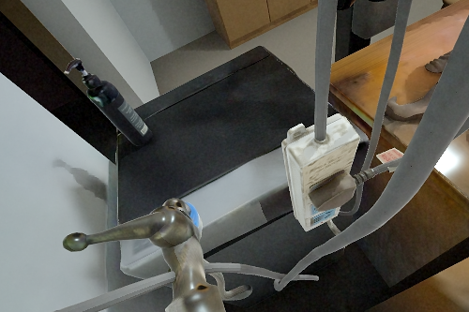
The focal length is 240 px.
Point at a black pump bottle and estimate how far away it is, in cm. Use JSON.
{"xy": [122, 111], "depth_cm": 56.9}
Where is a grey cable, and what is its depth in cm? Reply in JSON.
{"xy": [385, 89], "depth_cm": 17.1}
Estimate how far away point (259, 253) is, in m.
0.652
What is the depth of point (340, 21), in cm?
95.7
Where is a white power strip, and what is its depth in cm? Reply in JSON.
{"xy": [299, 154], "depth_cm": 17.1}
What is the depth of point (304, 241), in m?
0.735
